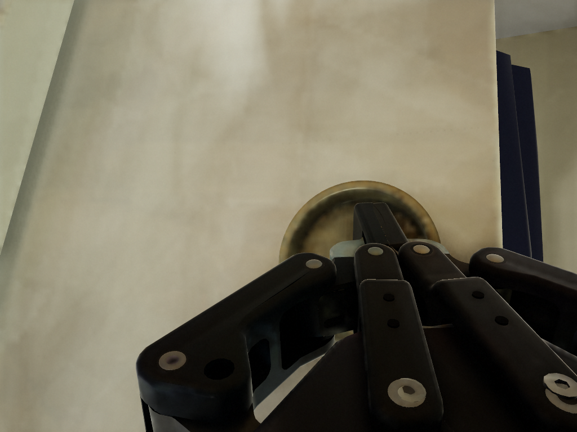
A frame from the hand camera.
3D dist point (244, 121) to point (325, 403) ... 152 millimeters
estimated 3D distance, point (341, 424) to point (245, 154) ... 144 millimeters
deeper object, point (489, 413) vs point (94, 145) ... point (94, 145)
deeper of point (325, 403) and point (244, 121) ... point (244, 121)
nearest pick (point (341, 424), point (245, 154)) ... point (341, 424)
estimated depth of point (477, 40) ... 178 millimeters
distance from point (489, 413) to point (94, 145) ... 226 millimeters
